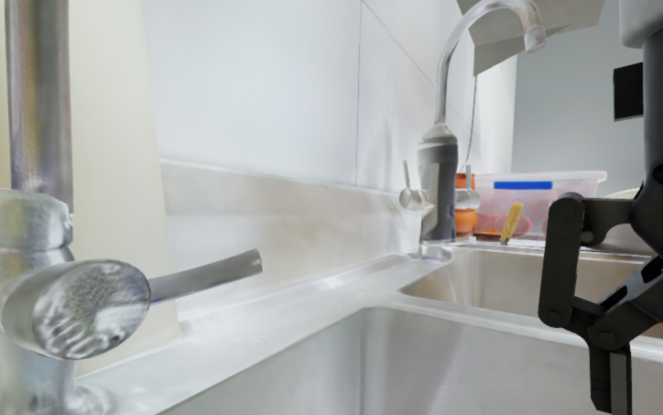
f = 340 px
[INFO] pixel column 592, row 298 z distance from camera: 64.1 cm
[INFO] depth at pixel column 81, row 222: 15.6 cm
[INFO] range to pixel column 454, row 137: 56.0 cm
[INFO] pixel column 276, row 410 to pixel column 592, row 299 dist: 69.5 cm
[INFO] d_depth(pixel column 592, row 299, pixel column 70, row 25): 47.5 cm
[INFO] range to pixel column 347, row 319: 25.2 cm
